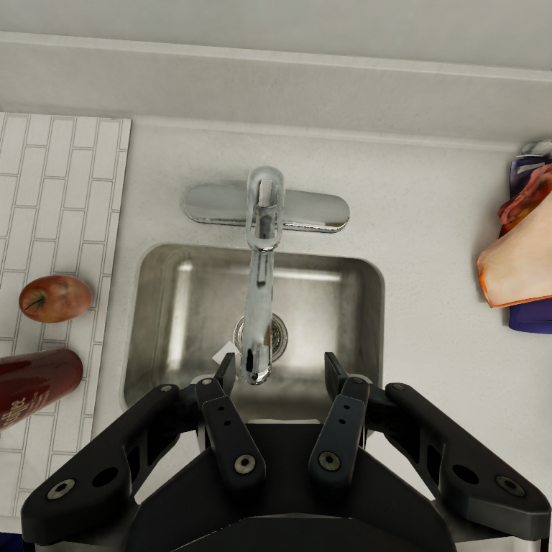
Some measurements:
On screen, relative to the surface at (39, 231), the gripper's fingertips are lower.
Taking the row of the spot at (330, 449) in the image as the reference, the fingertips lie above it.
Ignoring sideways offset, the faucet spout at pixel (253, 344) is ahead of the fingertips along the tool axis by 1.0 cm.
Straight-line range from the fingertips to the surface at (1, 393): 27.9 cm.
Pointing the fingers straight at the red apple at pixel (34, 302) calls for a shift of 29.5 cm to the left and 2.7 cm up.
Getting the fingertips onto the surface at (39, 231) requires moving 36.2 cm to the left, 12.2 cm up and 17.1 cm forward.
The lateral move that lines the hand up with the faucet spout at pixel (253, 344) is 2.1 cm to the left.
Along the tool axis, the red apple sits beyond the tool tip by 9.9 cm.
